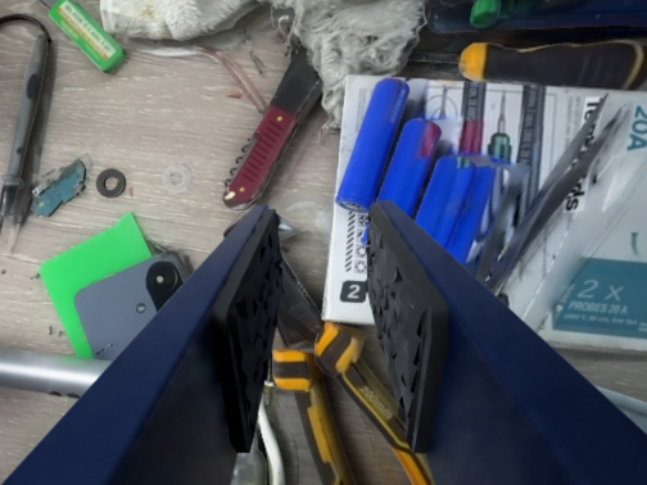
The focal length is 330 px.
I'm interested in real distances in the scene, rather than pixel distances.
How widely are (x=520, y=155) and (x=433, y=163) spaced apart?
0.045 meters

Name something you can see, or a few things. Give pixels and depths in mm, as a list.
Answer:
- grey test probe (36, 84): 207 mm
- dark grey tweezers (565, 171): 176 mm
- red handled knife (298, 98): 198 mm
- silver electric screwdriver (12, 368): 169 mm

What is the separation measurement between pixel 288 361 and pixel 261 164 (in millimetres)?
112

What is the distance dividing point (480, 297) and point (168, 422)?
0.116 ft

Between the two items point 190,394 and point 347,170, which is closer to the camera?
point 190,394

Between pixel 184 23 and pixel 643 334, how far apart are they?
0.299 m

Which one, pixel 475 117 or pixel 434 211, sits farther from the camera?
pixel 475 117

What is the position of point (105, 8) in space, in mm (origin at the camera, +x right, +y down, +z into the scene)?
(-127, -136, 193)

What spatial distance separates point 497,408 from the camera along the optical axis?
0.028 meters

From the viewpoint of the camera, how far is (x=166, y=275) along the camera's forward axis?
19.5 cm

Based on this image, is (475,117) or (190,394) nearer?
(190,394)

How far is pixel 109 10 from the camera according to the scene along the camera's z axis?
7.65 inches

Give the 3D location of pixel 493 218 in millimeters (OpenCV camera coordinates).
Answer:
(80, -10, 161)

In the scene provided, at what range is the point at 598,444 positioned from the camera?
0.022m

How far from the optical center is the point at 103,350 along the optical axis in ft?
0.621

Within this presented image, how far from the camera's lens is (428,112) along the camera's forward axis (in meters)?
0.184

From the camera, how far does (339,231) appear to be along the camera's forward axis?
17.6 cm

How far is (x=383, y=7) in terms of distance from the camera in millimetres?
194
